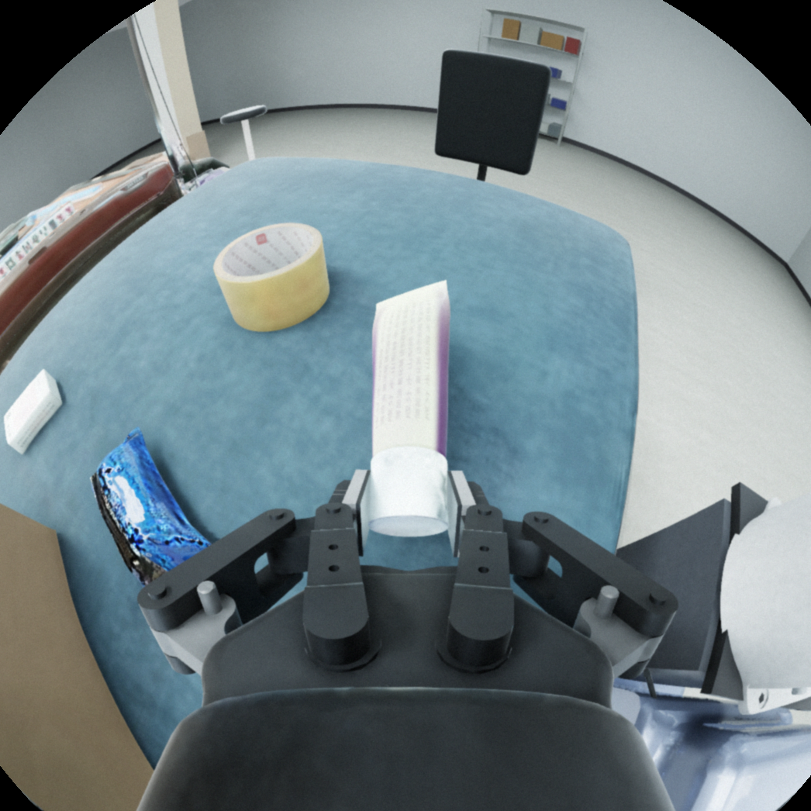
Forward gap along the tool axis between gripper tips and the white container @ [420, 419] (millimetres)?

About 9 mm.

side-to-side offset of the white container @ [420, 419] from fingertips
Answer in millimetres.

Right: 5 mm.

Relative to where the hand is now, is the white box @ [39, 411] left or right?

Left.

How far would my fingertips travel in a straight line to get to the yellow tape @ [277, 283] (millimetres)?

About 181 mm.

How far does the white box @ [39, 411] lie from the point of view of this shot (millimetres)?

About 203 mm.

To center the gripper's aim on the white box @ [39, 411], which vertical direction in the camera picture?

Up.

